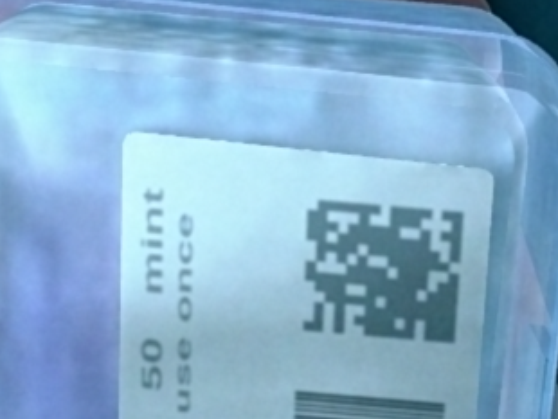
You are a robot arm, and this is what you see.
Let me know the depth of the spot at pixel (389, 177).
about 4.9 in

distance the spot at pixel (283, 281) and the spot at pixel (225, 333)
about 0.3 in

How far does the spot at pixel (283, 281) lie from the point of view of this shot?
about 5.0 in

